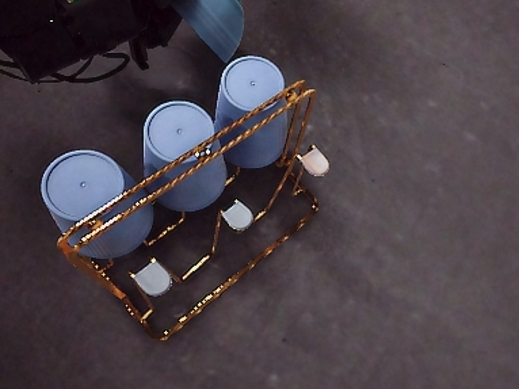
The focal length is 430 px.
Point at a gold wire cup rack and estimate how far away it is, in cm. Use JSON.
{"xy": [147, 281], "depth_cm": 31.0}
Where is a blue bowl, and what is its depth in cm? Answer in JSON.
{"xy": [208, 19], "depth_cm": 44.5}
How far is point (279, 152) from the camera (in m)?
0.481
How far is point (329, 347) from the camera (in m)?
0.465
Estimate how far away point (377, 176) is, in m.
0.553
